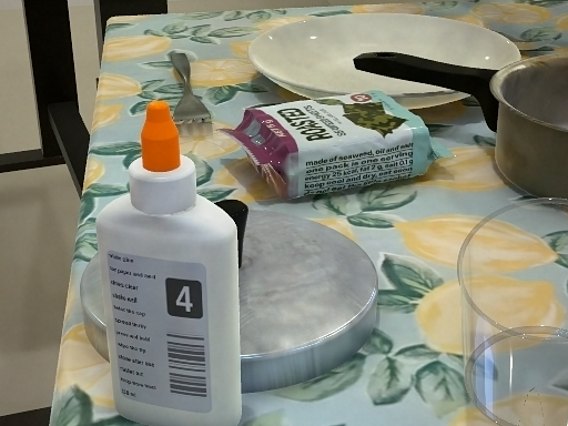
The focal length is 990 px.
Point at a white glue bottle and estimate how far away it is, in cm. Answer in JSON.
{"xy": [183, 263], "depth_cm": 39.0}
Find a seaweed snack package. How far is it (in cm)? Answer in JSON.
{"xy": [343, 155], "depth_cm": 62.5}
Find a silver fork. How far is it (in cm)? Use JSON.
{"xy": [184, 114], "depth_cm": 76.9}
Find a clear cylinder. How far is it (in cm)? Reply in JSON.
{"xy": [527, 291], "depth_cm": 40.7}
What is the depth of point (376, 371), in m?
0.472
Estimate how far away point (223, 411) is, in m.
0.426
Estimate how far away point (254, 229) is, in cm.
55.0
